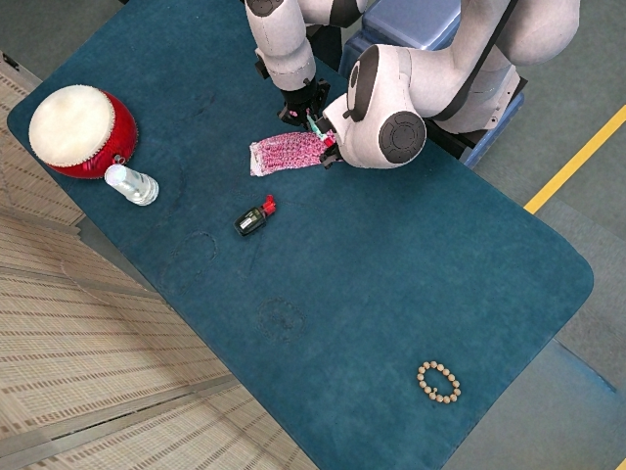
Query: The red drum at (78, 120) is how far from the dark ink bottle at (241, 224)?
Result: 46.4 cm
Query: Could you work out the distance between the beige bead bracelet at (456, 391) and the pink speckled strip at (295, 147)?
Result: 65.1 cm
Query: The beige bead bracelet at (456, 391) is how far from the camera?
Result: 78.0 cm
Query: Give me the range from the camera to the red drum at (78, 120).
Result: 92.4 cm
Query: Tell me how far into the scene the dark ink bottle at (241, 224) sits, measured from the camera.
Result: 89.7 cm
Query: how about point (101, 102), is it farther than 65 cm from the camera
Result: yes
